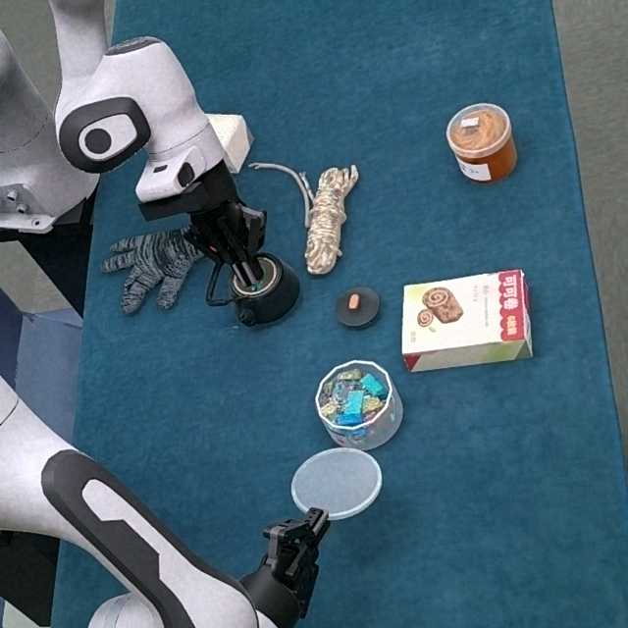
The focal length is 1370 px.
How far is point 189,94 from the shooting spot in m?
1.677

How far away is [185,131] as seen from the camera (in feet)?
5.498

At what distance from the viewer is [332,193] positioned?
73.40 inches

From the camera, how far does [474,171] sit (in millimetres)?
1820

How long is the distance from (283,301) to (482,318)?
278mm

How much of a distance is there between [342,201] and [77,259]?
18.82 inches

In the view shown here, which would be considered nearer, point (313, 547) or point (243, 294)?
point (313, 547)

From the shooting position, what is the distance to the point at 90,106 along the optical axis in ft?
5.393

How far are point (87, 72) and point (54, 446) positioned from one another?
698mm

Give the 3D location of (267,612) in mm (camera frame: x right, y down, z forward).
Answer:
(-46, 296, 1358)

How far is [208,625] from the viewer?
1186mm

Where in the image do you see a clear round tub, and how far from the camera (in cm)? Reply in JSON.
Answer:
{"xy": [371, 434], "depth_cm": 164.0}

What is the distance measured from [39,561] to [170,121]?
2.039 feet

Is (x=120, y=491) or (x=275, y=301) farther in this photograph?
(x=275, y=301)

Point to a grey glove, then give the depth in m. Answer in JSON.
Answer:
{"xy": [158, 261], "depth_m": 1.929}

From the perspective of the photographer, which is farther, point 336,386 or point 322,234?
point 322,234

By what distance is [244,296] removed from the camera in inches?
70.15

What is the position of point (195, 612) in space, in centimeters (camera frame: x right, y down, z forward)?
(-10.2, 25.9, 118.6)

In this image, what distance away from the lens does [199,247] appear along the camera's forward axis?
1.794 metres
